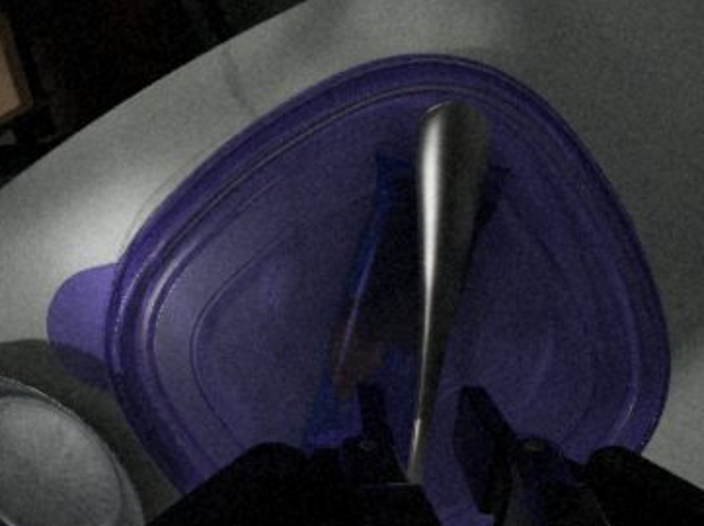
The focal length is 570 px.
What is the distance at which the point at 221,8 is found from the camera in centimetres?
103.4

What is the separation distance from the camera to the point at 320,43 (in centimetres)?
20.3

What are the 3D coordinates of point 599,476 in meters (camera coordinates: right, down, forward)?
(0.055, 0.045, 0.110)

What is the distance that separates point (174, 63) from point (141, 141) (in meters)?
0.961

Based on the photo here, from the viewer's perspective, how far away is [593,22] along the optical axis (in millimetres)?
204

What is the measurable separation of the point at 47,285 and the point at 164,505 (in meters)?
0.117

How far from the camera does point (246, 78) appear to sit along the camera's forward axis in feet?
0.670

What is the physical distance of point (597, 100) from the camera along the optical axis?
0.690 ft

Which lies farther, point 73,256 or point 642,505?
point 73,256

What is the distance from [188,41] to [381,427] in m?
1.086

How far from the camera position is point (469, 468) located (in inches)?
5.65

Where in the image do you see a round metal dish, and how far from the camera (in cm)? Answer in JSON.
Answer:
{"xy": [2, 507], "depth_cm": 23.6}

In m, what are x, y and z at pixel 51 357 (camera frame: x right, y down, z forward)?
(-0.133, 0.039, 0.223)

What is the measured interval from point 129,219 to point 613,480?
0.625 feet

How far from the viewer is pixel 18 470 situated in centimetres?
23.1

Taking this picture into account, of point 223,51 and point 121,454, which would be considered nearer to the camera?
point 223,51

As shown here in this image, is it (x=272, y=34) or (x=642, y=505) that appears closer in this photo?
(x=642, y=505)

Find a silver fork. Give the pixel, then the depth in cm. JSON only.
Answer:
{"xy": [453, 154], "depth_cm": 15.3}

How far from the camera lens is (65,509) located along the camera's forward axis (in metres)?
0.236
